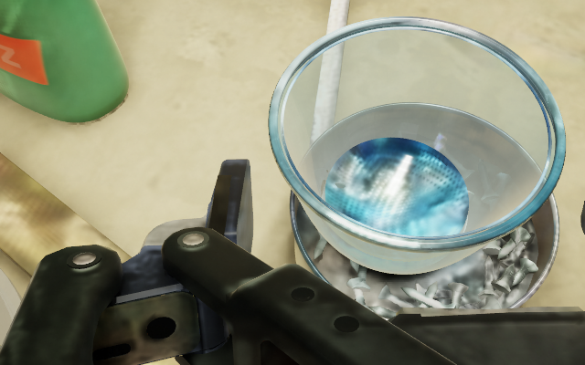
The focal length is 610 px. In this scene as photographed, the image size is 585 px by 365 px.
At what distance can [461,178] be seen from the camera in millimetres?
207

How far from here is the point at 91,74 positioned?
245 millimetres

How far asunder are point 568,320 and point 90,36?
0.202 meters

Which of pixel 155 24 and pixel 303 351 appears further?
pixel 155 24

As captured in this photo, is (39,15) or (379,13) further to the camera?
(379,13)

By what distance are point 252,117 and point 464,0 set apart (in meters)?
0.123

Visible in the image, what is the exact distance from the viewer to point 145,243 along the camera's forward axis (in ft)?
0.398

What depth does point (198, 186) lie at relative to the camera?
0.243 m

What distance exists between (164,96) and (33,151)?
0.059 meters

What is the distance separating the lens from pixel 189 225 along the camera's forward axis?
12.6cm

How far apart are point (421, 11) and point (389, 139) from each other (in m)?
0.106

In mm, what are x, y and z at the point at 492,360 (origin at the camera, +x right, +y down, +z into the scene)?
(28, 25, 87)

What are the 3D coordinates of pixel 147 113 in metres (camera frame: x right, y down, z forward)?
(-0.062, -0.030, 0.264)

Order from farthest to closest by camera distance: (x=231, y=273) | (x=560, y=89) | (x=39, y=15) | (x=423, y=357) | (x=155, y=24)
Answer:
(x=155, y=24) → (x=560, y=89) → (x=39, y=15) → (x=231, y=273) → (x=423, y=357)

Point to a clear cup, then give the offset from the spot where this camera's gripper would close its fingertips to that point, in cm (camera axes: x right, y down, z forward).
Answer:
[388,119], offset (0.1, -1.8, 4.4)

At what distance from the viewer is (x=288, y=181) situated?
0.160 metres

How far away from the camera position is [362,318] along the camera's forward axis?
8.5cm

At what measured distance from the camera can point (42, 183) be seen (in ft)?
0.804
